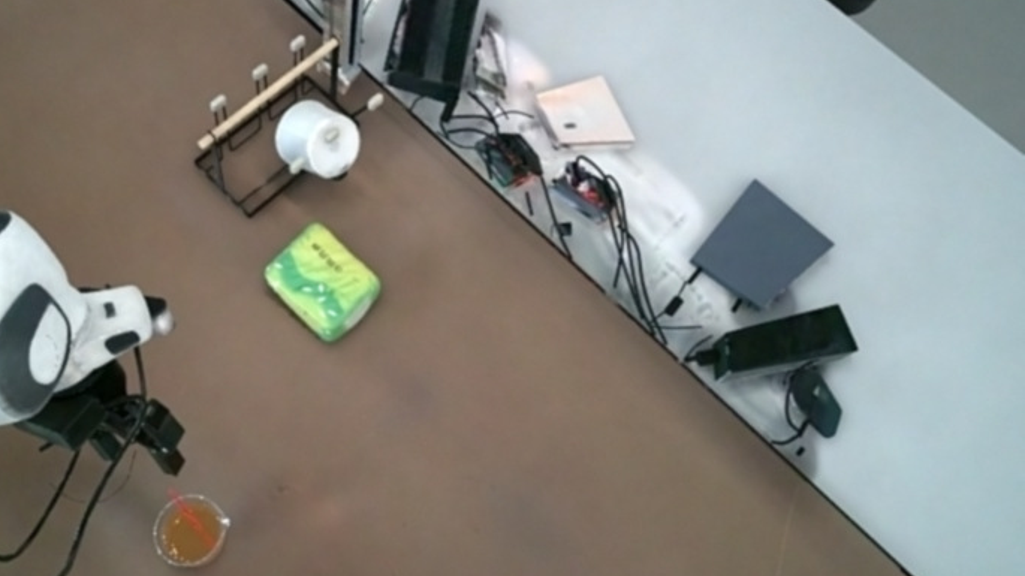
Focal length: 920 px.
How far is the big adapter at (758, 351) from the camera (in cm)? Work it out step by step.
True span ≈ 23.0 cm
Edges: (700, 366), (849, 329)
Apparent span = √((849 - 700)² + (366 - 329)²) = 154 px
Depth = focal length · true span / apparent span = 920 · 23.0 / 154 = 137.4 cm
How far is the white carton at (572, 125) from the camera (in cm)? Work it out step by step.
True span ≈ 12.9 cm
Edges: (548, 137), (617, 105)
Apparent span = √((617 - 548)² + (137 - 105)²) = 76 px
Depth = focal length · true span / apparent span = 920 · 12.9 / 76 = 156.2 cm
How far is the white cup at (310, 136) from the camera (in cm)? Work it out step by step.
True span ≈ 11.3 cm
Edges: (280, 121), (354, 158)
Apparent span = √((354 - 280)² + (158 - 121)²) = 83 px
Depth = focal length · true span / apparent span = 920 · 11.3 / 83 = 125.3 cm
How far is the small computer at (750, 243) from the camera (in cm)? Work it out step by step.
True span ≈ 14.0 cm
Edges: (721, 220), (795, 279)
Apparent span = √((795 - 721)² + (279 - 220)²) = 95 px
Depth = focal length · true span / apparent span = 920 · 14.0 / 95 = 135.6 cm
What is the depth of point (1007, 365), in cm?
141.8
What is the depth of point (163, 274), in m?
1.291
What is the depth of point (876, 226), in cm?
149.4
